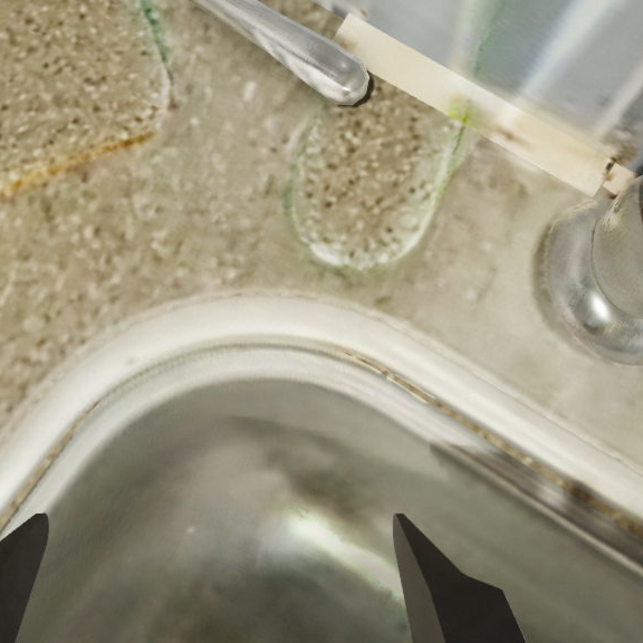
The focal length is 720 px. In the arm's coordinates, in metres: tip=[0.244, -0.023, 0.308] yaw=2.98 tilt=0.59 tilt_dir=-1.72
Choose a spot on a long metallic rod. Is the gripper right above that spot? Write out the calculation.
Long metallic rod: at (296, 48)
Going straight down, the gripper lands at: (248, 522)
Gap right in the image ≈ 0.021 m
Gap up in the image ≈ 0.159 m
Image right, in the arm's axes = (cos(yaw), sin(yaw)) = (cos(2.98), sin(2.98)) = (-0.987, 0.161)
Image up, in the arm's axes = (-sin(yaw), cos(yaw)) = (-0.161, -0.987)
Move = gap right * image right + gap up * image up = 0.021 * (-0.987, 0.161) + 0.159 * (-0.161, -0.987) = (-0.046, -0.154) m
Goal = tip + move = (0.244, -0.023) + (-0.046, -0.154) = (0.198, -0.177) m
Length of the move = sqrt((-0.046)^2 + (-0.154)^2) = 0.161 m
Lined up (within 0.02 m)? 0.161 >= 0.02, so no
